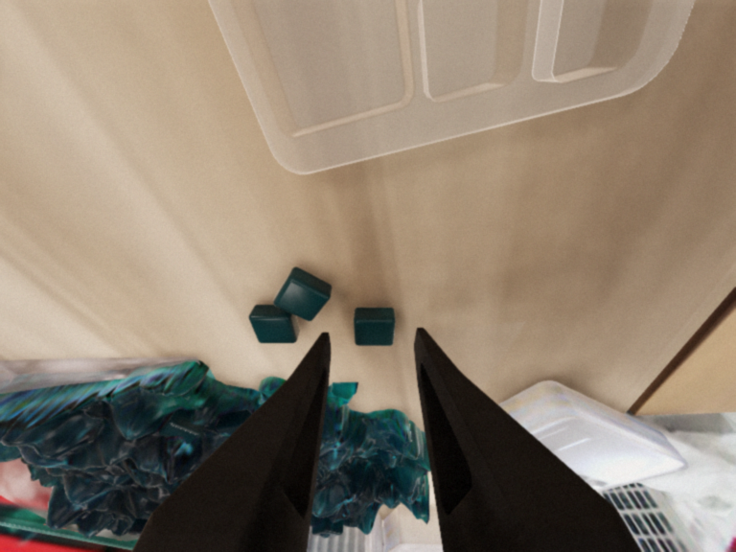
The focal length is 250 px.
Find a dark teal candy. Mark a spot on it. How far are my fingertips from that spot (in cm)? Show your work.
Where the fingertips would meet: at (372, 339), depth ≈ 11.8 cm
Dark teal candy: at (375, 325), depth ≈ 11.8 cm
Forward = object depth − fingertip depth = 11.8 − 11.8 = 0.0 cm
Right of the fingertips ≈ 0.1 cm
Down from the fingertips ≈ -0.6 cm
Distance = √(forward² + right² + down²) = √(0.0² + 0.1² + (-0.6)²) = 0.6 cm
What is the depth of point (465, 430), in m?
0.062
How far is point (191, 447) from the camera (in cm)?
16.1
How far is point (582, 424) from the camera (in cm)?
14.4
